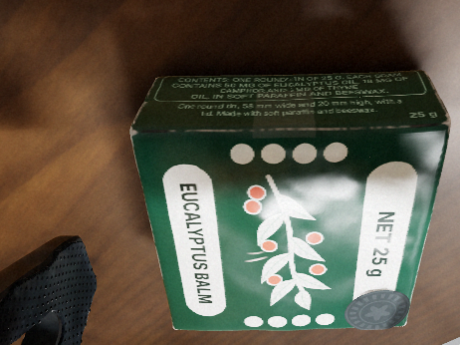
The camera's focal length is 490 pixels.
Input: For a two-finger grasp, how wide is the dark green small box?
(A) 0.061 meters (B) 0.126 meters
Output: A
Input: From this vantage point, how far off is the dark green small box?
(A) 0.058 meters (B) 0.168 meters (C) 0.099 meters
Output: C
